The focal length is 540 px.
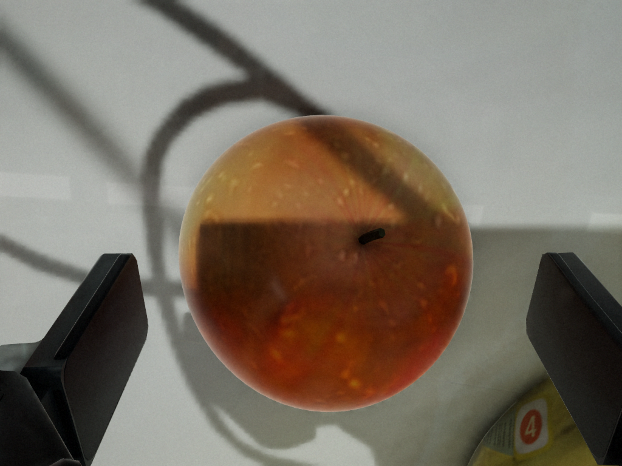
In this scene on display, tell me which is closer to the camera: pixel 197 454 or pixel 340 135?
pixel 340 135

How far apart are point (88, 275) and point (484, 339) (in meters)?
0.13

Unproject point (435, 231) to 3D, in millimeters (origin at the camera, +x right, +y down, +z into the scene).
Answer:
(26, 0, 114)

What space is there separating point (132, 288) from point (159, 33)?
68mm

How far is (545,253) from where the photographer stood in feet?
0.37

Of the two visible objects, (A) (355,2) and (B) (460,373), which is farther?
(B) (460,373)

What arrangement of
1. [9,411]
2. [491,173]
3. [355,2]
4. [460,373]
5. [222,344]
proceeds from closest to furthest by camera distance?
[9,411] < [222,344] < [355,2] < [491,173] < [460,373]

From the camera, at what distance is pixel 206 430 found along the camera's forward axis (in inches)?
7.85

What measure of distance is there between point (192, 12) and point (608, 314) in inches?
4.55

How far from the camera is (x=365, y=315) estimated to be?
10.4 centimetres

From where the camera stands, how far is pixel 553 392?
0.18 metres

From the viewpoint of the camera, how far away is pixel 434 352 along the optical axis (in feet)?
0.37

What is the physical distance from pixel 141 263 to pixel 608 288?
15.0cm

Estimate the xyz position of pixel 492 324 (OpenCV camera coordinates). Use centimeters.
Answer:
(6.1, 3.1, 18.0)

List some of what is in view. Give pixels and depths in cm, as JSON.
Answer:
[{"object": "red apple", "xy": [344, 205], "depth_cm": 11.0}]

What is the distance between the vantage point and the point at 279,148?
11.2 cm

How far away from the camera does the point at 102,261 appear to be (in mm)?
108

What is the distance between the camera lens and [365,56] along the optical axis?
14.2 centimetres
